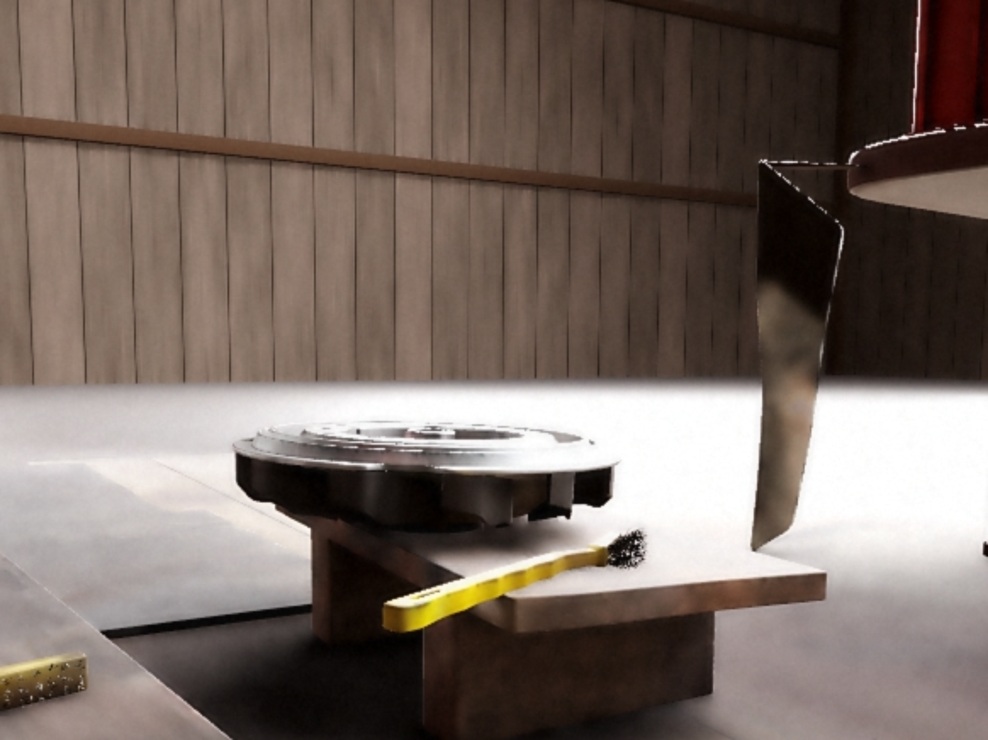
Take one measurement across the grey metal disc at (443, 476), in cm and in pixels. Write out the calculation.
True size ≈ 20.0 cm
Endpoints: (235, 476), (614, 476)
Size in the image = 614 − 235 = 379 px
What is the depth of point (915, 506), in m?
1.202
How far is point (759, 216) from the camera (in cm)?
90.0
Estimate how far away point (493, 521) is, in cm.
48.8
